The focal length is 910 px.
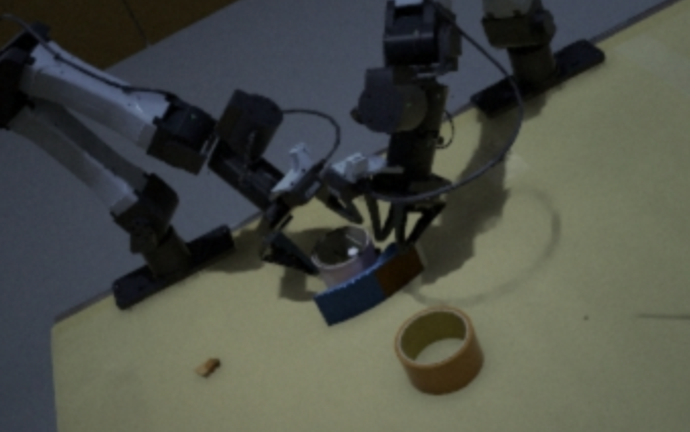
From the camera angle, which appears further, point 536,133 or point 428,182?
point 536,133

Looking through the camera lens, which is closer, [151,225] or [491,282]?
[491,282]

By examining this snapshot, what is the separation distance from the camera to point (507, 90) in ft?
4.610

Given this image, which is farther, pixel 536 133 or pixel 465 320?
pixel 536 133

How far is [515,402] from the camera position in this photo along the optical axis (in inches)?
38.29

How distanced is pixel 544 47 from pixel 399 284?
1.439ft

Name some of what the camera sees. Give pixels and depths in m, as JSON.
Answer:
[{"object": "brown tape roll", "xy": [448, 382], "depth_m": 1.002}, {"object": "blue curved panel", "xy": [353, 298], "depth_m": 1.145}]

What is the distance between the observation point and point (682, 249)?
41.54 inches

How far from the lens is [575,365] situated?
3.224 feet

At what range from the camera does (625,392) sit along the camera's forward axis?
3.067ft

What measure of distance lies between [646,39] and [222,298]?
2.420ft

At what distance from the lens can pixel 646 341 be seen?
3.198ft

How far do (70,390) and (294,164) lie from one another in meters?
0.458

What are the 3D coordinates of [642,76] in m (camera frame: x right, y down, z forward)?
(0.423, -0.198, 1.334)

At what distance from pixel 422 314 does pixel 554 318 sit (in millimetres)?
149

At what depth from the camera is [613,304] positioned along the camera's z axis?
1.029 m

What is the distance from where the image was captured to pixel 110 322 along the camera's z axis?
134.1 centimetres

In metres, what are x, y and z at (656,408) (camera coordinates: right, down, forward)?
(0.306, 0.190, 0.908)
